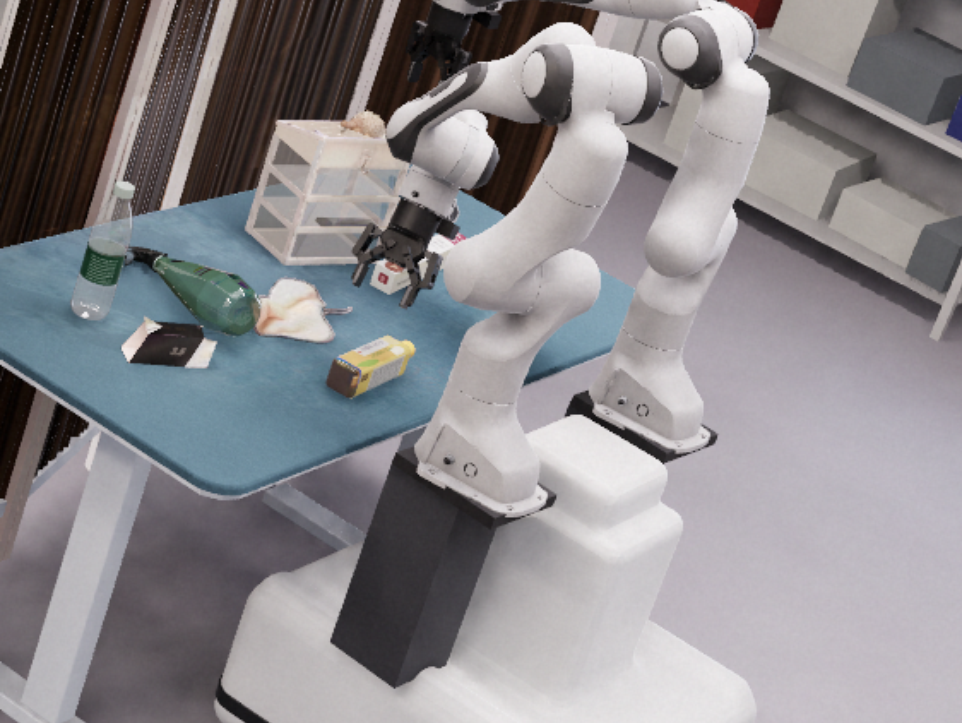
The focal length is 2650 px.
For the green bottle seen at <228, 314>, is its width over 0.2 metres? Write 1 for yes and 0 for no. -> 0
Is the yellow drink bottle seen at <382, 352>'s width under 0.03 metres? Write 1 for yes and 0 for no. -> 0
What's the z-distance of the green bottle seen at <228, 314> from the camera in metres? -> 4.25 metres
